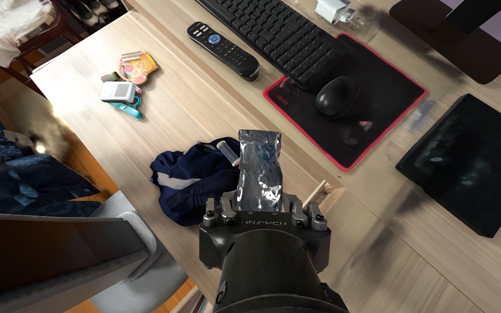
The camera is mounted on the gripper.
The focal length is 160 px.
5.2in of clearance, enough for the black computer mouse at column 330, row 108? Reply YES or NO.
YES.
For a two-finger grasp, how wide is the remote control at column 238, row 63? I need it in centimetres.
Maybe 4.7cm.
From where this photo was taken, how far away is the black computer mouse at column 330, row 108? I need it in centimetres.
That's 27.8cm.
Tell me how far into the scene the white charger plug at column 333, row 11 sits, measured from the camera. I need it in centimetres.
34.3cm from the camera.
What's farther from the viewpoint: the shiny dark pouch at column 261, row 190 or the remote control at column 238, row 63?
The remote control is the more distant one.
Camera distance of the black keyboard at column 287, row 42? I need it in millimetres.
It's 321mm away.
